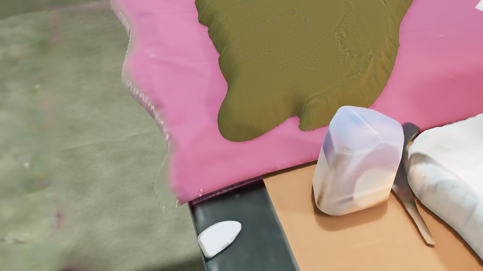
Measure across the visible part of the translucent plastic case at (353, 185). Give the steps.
Actual span ≈ 5.5 cm
Opposite edges: (313, 177), (389, 193)
Apparent span = sqrt((389 - 313)^2 + (193 - 177)^2) = 78 px
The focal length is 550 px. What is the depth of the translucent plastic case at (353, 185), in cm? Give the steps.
Distance from the camera = focal length * actual span / apparent span = 550 * 5.5 / 78 = 38.8 cm
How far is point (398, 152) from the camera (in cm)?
35.5
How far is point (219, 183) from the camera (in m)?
0.39
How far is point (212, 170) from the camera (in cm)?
40.0
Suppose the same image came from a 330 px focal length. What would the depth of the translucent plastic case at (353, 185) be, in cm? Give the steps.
Distance from the camera = focal length * actual span / apparent span = 330 * 5.5 / 78 = 23.3 cm
